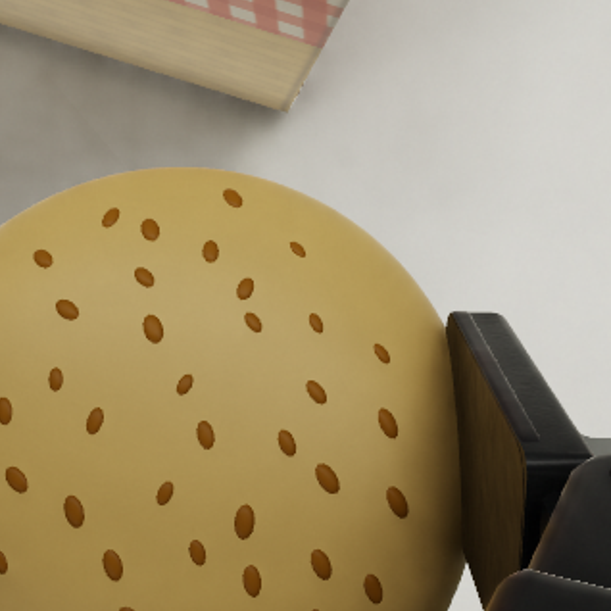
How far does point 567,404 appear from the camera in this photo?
0.899ft

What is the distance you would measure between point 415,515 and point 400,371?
0.048 ft

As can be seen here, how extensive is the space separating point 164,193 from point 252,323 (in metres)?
0.02

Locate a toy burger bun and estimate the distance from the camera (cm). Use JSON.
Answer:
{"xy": [100, 435], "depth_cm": 11.6}

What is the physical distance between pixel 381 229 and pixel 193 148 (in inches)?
2.07

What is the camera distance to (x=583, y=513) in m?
0.08

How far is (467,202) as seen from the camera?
0.29 m

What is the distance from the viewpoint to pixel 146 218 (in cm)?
12.6

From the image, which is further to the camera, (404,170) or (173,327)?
(404,170)

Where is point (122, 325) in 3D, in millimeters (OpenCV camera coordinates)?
(-19, 2, 120)

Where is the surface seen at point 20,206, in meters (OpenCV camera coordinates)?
(-0.072, -0.025, 0.286)

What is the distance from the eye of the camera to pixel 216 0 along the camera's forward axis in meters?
0.23

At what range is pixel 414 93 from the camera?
0.30m

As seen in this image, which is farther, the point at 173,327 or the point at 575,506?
the point at 173,327

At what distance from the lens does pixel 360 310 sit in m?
0.12

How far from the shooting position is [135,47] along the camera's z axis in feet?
0.93

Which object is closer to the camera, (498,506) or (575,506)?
(575,506)

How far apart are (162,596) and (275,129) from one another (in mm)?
197
